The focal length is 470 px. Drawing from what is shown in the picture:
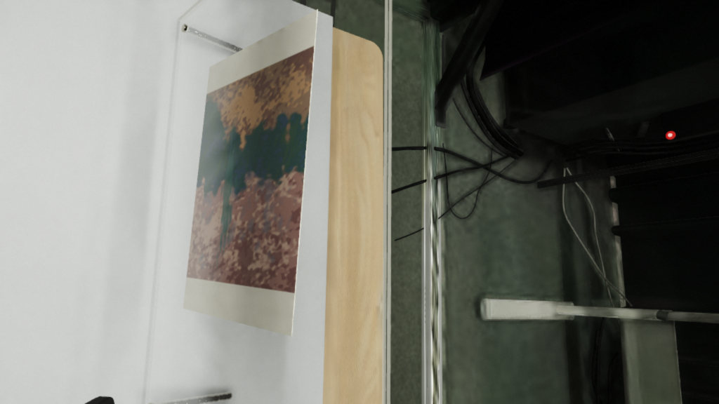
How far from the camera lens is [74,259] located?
0.346 meters

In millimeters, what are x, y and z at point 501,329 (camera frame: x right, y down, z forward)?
(456, 409, 1500)

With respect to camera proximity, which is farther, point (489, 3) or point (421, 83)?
point (421, 83)

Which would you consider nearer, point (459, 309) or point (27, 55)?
point (27, 55)

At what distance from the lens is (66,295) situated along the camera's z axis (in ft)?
1.117

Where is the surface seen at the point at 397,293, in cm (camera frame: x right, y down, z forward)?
(10.4, 25.0, 127.5)

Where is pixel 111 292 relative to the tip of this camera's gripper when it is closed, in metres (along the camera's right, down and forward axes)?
(-0.187, 0.021, 0.256)

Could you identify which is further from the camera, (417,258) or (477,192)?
(477,192)

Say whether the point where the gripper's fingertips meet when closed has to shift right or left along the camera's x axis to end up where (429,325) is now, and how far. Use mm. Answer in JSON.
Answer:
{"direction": "right", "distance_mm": 193}

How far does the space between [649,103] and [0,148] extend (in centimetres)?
156.2

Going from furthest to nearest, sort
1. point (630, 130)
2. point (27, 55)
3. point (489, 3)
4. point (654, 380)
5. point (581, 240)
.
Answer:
point (581, 240) → point (630, 130) → point (654, 380) → point (489, 3) → point (27, 55)

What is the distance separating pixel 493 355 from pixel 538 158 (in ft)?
2.453

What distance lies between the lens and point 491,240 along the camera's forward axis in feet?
5.018

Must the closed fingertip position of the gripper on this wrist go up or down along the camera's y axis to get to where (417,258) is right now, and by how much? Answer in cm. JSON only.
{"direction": "down", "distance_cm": 11.3}

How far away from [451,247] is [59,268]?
1190 mm

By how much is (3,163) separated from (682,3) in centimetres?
145.9

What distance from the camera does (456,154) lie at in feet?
4.679

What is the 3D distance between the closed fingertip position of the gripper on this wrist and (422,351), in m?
1.251

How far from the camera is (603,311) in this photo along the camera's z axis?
1487 millimetres

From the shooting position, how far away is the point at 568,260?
1.756 metres

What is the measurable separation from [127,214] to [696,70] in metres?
1.361

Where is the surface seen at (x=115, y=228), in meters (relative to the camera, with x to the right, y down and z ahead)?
(-0.191, 0.021, 0.365)

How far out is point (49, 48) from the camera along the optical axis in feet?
1.167

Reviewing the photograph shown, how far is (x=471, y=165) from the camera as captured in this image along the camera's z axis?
152.4 centimetres

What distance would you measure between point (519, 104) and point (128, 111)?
140.5 cm

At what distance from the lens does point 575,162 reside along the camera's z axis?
6.134 ft

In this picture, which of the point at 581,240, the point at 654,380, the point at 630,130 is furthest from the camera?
the point at 581,240
